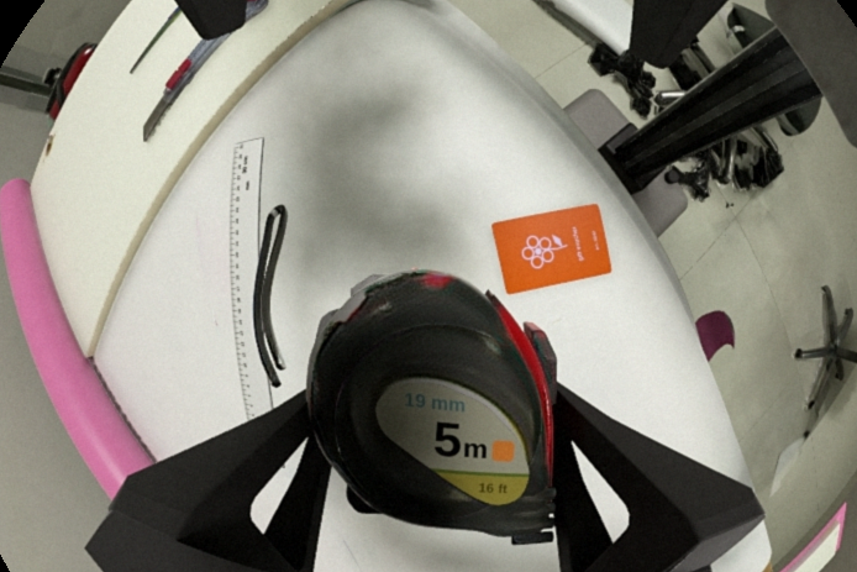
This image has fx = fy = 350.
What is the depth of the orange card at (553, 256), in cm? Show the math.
Real size ≈ 5.5 cm
Edges: (544, 212), (559, 284)
Size in the image = √((559 − 544)² + (284 − 212)²) = 74 px
Depth = focal length × real size ÷ size in the image = 350 × 5.5 ÷ 74 = 26.0 cm
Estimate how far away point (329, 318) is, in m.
0.09
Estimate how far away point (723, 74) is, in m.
0.30
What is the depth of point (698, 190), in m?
0.96
